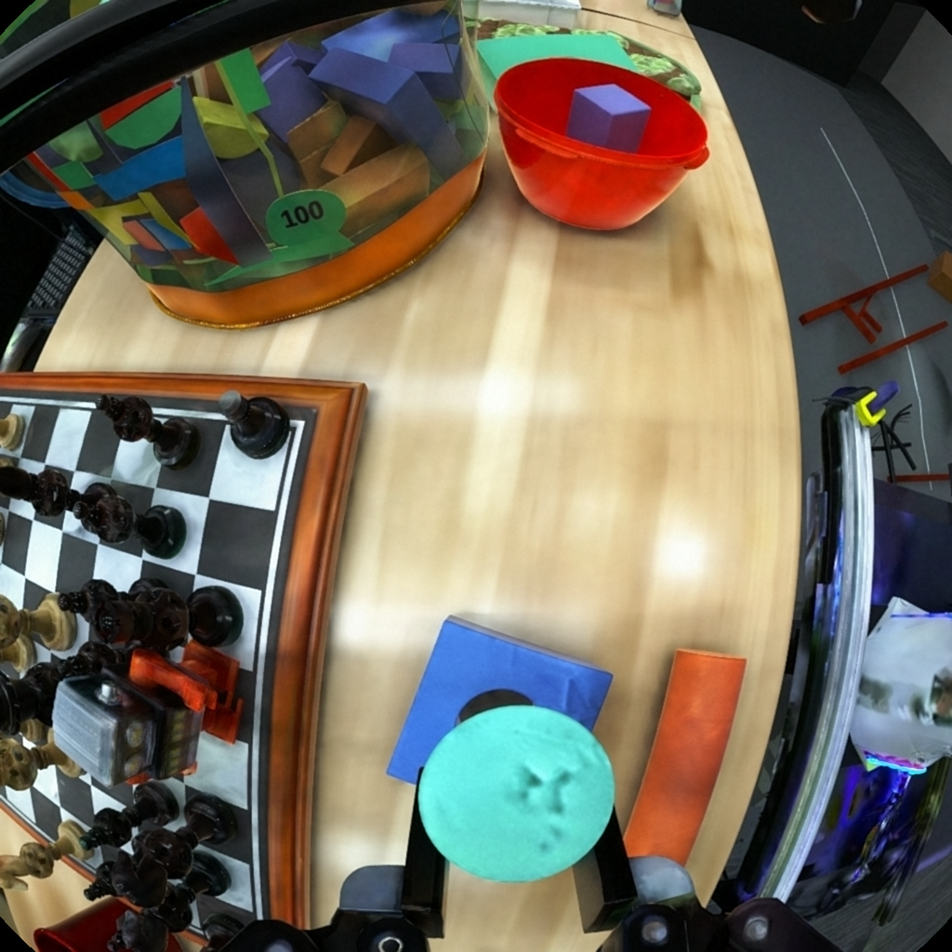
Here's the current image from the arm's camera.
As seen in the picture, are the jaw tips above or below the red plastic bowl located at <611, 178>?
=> below
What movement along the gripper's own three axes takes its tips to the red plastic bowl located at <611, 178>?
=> 6.7 centimetres right, 19.8 centimetres up, 17.6 centimetres forward
